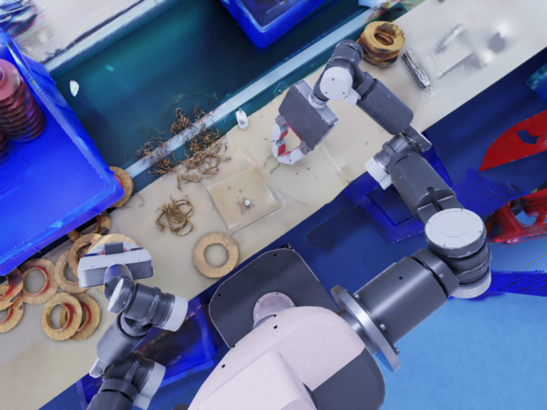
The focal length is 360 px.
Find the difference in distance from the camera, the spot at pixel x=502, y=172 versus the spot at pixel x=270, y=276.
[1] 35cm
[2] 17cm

1

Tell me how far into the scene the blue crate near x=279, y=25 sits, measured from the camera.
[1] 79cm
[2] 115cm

2

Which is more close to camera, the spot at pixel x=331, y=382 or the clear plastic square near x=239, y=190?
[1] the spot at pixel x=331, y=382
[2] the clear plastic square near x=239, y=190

1

